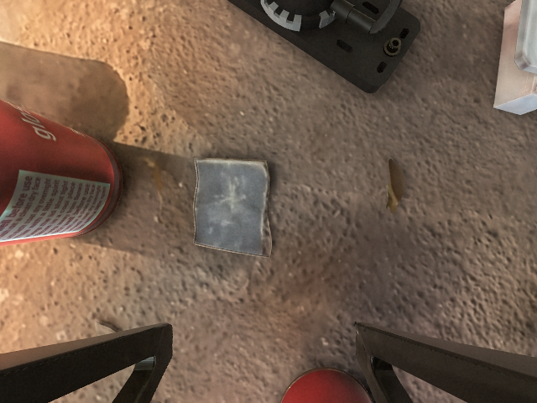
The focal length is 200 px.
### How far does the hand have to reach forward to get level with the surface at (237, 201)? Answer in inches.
approximately 3.1 inches

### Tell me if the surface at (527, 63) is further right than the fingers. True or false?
true

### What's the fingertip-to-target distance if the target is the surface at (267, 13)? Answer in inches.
approximately 8.8 inches

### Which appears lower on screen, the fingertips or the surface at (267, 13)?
the fingertips

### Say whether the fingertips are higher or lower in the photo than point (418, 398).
higher

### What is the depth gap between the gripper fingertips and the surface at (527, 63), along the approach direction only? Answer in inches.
approximately 1.9 inches

